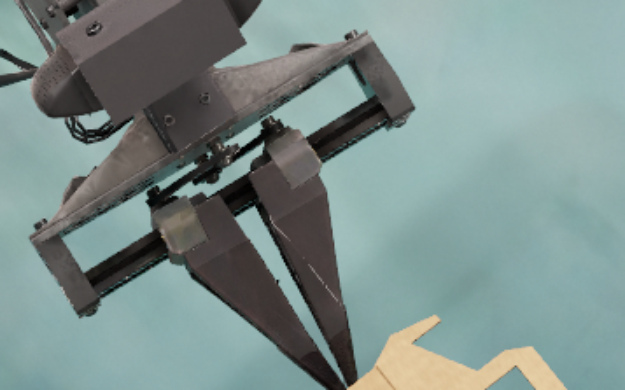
Question: Looking at this photo, what's the depth of pixel (x=27, y=249)? [m]
Answer: Around 1.92 m.

Question: So is pixel (x=238, y=362) further from the camera than 4.6 m, would you say? Reply YES or NO.
Answer: NO

Question: How far would I have to move to get from pixel (x=238, y=362) to pixel (x=468, y=179) in a straight line? [m]
Answer: I get 0.12 m.

Question: Depth reading at pixel (x=28, y=165)? [m]
Answer: I'd say 1.93 m.

Question: So how far away from us is pixel (x=202, y=369) in this picture? [m]
Answer: That's 1.90 m.

Question: Guess how far pixel (x=316, y=238) is from the lens. [m]
Answer: Around 1.73 m.

Question: What is the depth value of pixel (x=613, y=146)? [m]
Answer: 1.91 m.

